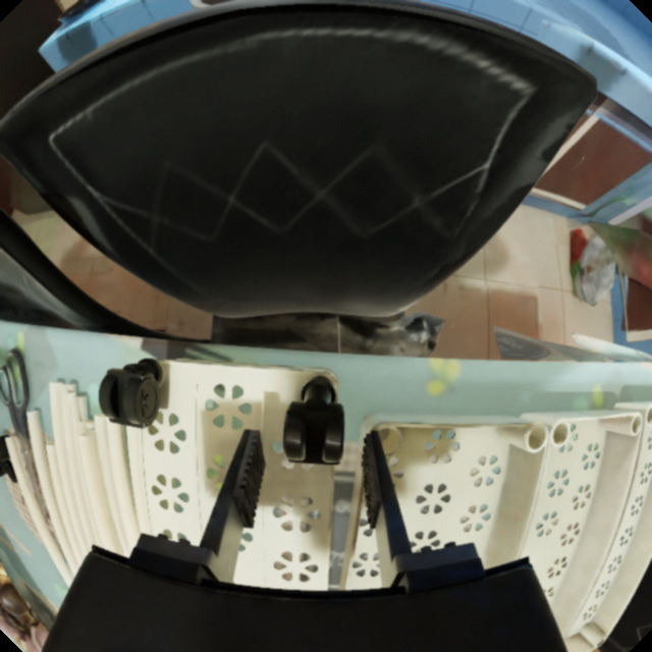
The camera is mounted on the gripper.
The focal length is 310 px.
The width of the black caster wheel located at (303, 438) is 2.7 cm.
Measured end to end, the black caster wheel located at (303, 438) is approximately 4.6 cm.
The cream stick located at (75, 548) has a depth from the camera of 18.5 cm.
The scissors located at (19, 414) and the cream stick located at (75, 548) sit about 15.9 cm from each other.
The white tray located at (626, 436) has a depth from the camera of 17.7 cm.
